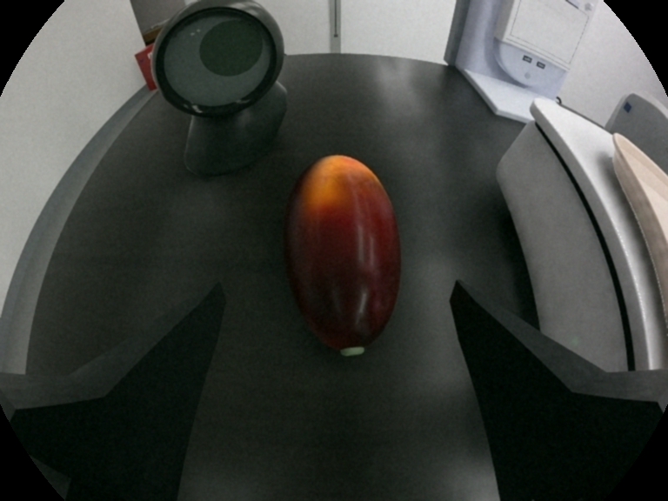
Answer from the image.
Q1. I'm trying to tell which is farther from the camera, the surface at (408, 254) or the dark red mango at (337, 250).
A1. The surface at (408, 254) is the more distant one.

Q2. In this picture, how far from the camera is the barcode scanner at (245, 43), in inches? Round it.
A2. 5 in from the camera.

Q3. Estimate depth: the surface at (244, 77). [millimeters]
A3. That's 147 mm.

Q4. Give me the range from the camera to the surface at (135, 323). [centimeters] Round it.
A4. The depth is 15 cm.

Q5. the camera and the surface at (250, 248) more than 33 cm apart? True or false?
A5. False.

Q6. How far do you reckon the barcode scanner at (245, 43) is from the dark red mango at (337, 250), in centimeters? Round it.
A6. It comes to 15 cm.

